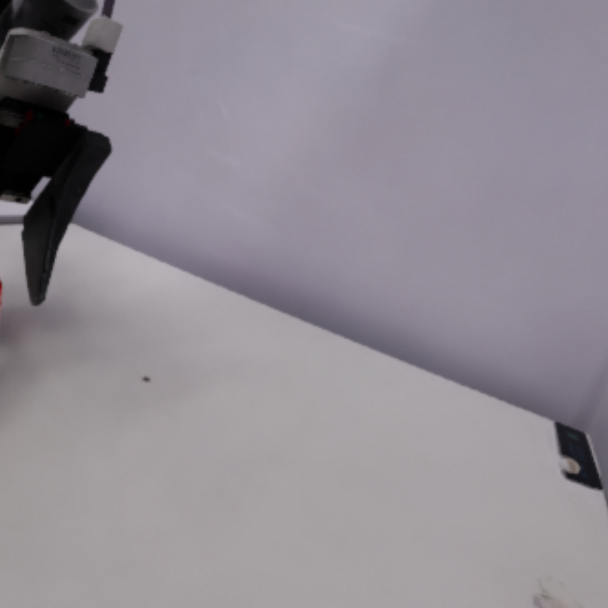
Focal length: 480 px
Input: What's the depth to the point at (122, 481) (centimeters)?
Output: 20.3
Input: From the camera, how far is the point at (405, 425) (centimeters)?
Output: 34.6
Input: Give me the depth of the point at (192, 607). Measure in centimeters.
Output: 15.0
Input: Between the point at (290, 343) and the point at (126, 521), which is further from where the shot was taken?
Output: point at (290, 343)
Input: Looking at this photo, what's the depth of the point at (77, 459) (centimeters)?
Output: 20.4
